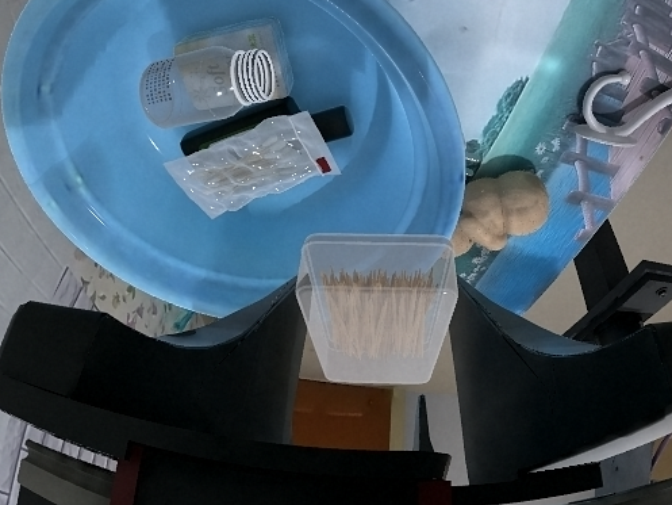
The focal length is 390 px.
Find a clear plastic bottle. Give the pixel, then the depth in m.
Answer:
[184, 90], 0.177 m

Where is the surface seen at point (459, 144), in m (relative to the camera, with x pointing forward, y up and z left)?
(0.139, 0.042, -0.047)

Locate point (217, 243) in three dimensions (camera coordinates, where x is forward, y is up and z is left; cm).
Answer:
(29.5, 0.7, 9.4)

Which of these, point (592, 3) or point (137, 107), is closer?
point (592, 3)

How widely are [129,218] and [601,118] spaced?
13.60 inches

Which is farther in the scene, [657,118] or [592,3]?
[657,118]

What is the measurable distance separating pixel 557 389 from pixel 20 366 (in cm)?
7.8

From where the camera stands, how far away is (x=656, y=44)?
15.5 cm

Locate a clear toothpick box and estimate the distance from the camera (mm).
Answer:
(411, 289), 119 mm

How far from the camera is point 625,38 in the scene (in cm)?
16.0

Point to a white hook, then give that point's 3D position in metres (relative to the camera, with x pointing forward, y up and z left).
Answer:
[622, 134], at (0.196, 0.078, -0.188)

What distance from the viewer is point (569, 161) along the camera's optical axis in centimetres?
24.4

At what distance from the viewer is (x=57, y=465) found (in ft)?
0.113

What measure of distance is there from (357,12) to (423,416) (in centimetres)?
21.5

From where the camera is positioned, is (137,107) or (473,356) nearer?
(473,356)

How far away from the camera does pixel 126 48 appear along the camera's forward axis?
19.9 centimetres

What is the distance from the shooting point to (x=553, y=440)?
0.171 ft

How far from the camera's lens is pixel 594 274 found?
431 mm

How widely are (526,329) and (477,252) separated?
0.899 feet

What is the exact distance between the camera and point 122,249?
0.843 feet
